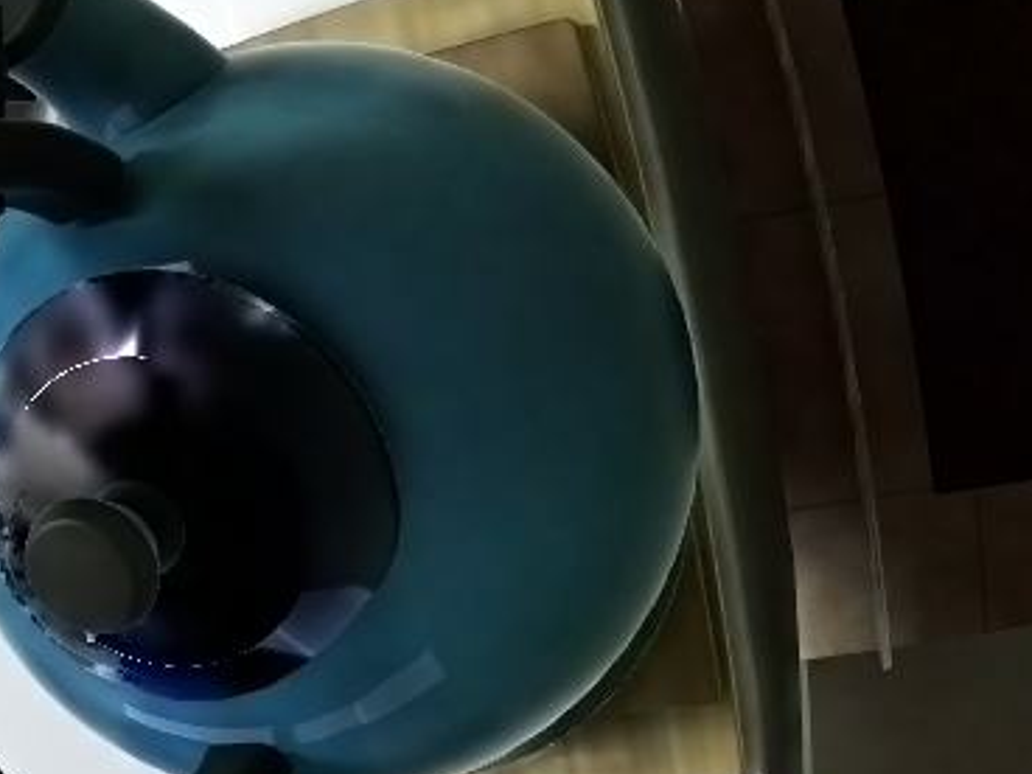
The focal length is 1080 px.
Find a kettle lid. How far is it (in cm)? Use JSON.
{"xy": [178, 492], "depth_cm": 20.9}
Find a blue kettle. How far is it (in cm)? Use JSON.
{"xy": [573, 494], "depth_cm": 21.9}
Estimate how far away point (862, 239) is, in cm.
112.4
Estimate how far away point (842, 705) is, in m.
1.114
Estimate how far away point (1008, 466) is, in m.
1.113
